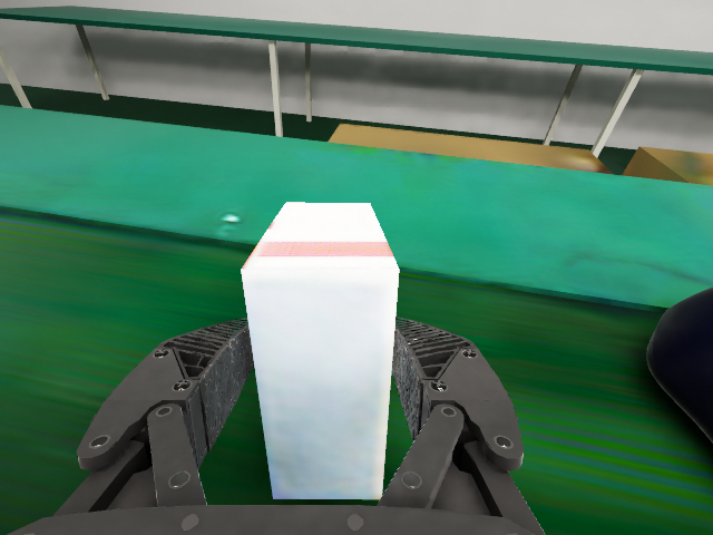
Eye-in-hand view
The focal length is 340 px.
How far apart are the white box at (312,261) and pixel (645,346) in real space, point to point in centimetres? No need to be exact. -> Approximately 37 centimeters
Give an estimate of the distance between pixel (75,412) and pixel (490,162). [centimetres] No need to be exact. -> Approximately 70 centimeters
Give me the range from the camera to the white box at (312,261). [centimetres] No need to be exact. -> Approximately 14 centimeters
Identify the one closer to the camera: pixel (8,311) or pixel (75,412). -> Pixel (75,412)
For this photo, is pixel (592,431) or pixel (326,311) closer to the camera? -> Pixel (326,311)
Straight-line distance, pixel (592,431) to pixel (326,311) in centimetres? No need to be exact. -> Approximately 26 centimeters
